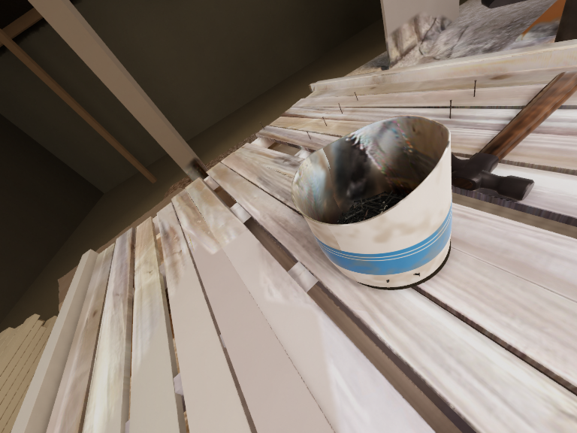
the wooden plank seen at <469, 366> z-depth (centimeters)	19.9
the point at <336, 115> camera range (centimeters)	70.0
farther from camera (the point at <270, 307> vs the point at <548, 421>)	point at <270, 307>
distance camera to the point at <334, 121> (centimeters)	67.3
